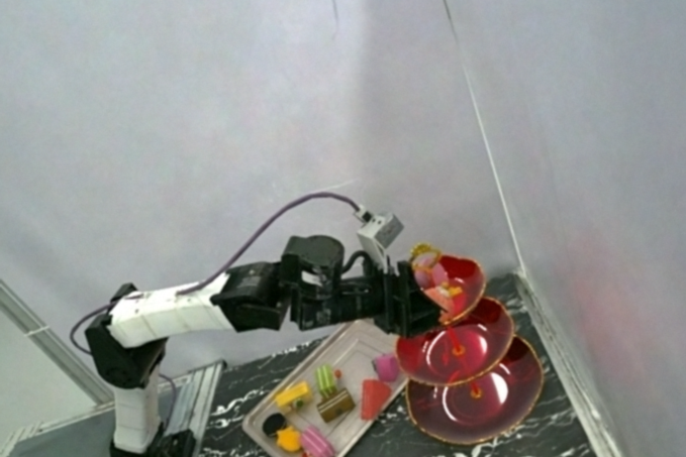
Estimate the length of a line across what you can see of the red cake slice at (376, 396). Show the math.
Real span ≈ 5.7 cm
Opposite edges: (375, 413), (377, 380)
Apparent span = √((377 - 375)² + (413 - 380)²) = 33 px
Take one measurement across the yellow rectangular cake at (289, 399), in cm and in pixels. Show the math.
Real span ≈ 6.8 cm
Opposite edges: (277, 406), (310, 390)
Apparent span = √((310 - 277)² + (406 - 390)²) = 37 px
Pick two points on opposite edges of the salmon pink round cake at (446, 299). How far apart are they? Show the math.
Real span ≈ 4.1 cm
Opposite edges: (440, 286), (453, 312)
Apparent span = √((453 - 440)² + (312 - 286)²) = 29 px
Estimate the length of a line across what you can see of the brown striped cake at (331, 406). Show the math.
Real span ≈ 6.8 cm
Opposite edges: (319, 414), (351, 395)
Apparent span = √((351 - 319)² + (414 - 395)²) = 37 px
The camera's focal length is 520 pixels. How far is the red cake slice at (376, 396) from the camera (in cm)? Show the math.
Depth = focal length × real span / apparent span = 520 × 5.7 / 33 = 89.8 cm
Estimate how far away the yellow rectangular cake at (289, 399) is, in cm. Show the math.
Depth = focal length × real span / apparent span = 520 × 6.8 / 37 = 95.6 cm
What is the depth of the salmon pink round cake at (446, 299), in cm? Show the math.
Depth = focal length × real span / apparent span = 520 × 4.1 / 29 = 73.5 cm
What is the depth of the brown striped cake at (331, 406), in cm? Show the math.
Depth = focal length × real span / apparent span = 520 × 6.8 / 37 = 95.6 cm
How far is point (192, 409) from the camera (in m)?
1.159
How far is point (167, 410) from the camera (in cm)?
117.0
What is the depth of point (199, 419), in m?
1.117
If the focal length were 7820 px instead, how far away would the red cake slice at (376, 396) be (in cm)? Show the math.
Depth = focal length × real span / apparent span = 7820 × 5.7 / 33 = 1350.7 cm
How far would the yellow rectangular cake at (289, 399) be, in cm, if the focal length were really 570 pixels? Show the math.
Depth = focal length × real span / apparent span = 570 × 6.8 / 37 = 104.8 cm
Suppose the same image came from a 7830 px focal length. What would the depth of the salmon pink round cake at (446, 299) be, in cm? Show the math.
Depth = focal length × real span / apparent span = 7830 × 4.1 / 29 = 1107.0 cm
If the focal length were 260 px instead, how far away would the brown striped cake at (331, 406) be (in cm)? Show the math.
Depth = focal length × real span / apparent span = 260 × 6.8 / 37 = 47.8 cm
